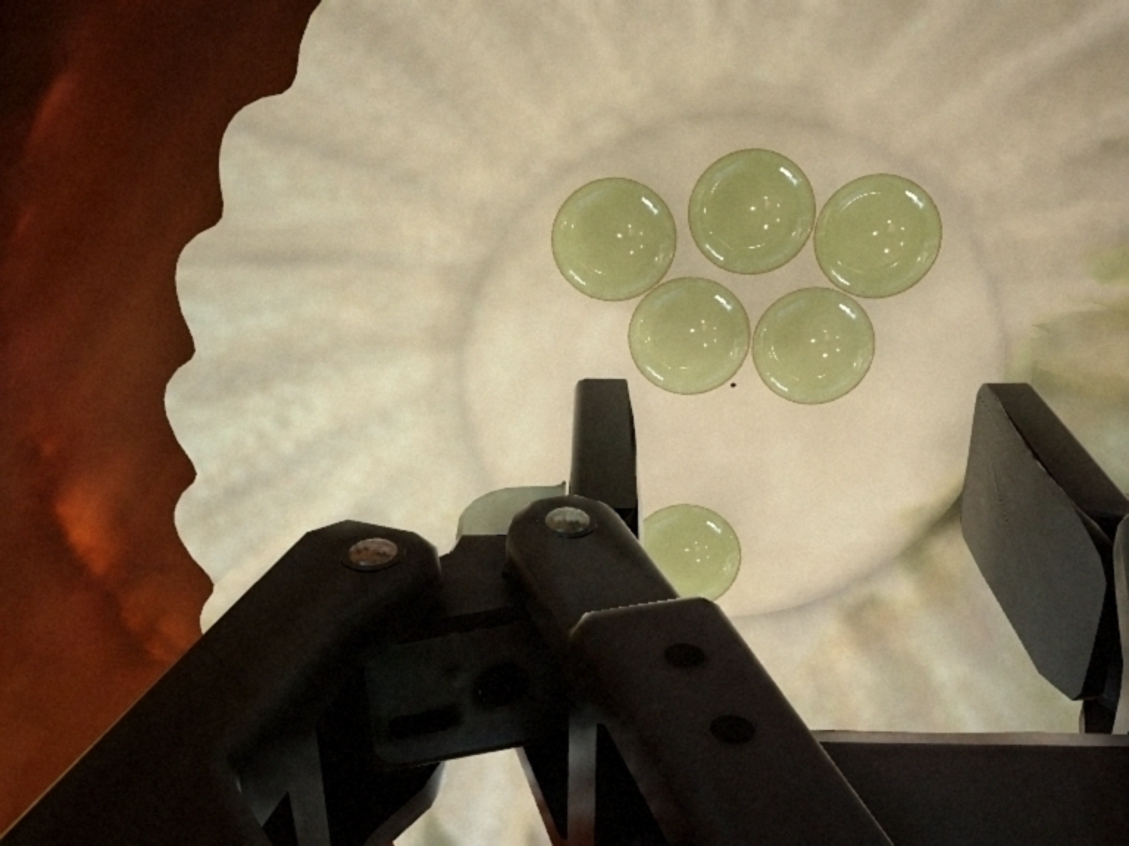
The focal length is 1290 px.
### Am I right that the green glass disc at <872, 251> is wider than 0.008 m?
1: Yes 2: No
1

